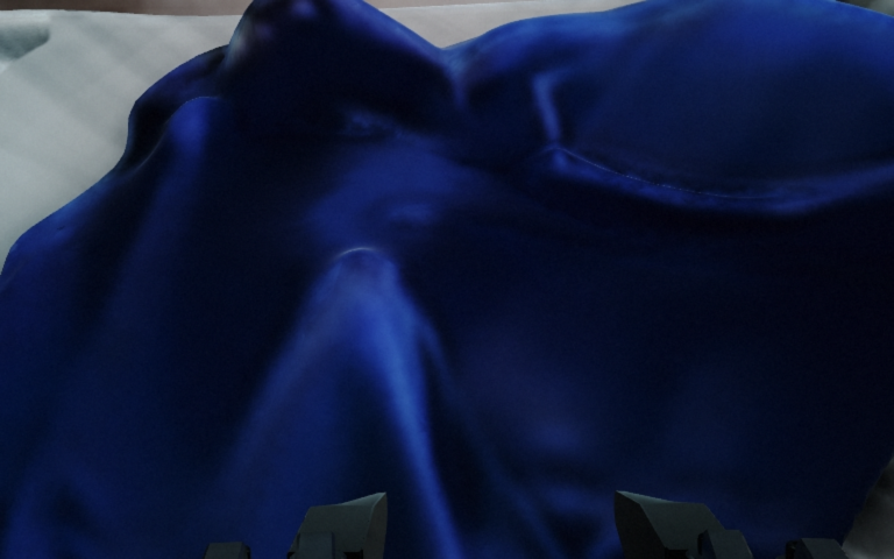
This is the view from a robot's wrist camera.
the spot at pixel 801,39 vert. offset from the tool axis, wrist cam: up by 12.5 cm
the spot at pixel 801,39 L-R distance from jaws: right by 10.9 cm
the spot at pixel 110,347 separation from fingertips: 15.0 cm
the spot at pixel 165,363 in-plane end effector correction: left by 9.7 cm and up by 2.0 cm
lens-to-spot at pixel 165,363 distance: 30.7 cm
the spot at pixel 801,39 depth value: 35.5 cm
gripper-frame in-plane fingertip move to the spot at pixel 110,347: left by 11.8 cm and up by 2.3 cm
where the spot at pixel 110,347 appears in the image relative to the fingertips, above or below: above
